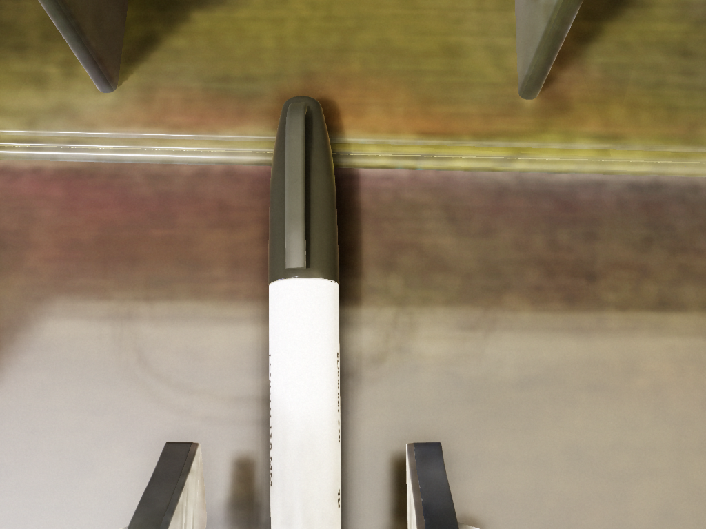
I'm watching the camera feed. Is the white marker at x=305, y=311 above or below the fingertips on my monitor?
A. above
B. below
A. above

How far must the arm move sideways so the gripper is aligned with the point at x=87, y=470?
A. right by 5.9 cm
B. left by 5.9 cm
B. left by 5.9 cm

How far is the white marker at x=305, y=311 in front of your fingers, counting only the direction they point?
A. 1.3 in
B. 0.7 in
A. 1.3 in

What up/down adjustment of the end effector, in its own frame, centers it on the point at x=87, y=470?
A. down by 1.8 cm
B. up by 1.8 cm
A. down by 1.8 cm

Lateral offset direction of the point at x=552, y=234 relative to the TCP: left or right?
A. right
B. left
A. right

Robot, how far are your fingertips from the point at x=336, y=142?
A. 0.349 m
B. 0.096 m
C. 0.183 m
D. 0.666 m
B. 0.096 m

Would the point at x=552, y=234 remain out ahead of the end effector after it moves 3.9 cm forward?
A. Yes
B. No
A. Yes

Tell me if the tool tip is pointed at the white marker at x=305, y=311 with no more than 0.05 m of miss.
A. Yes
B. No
A. Yes

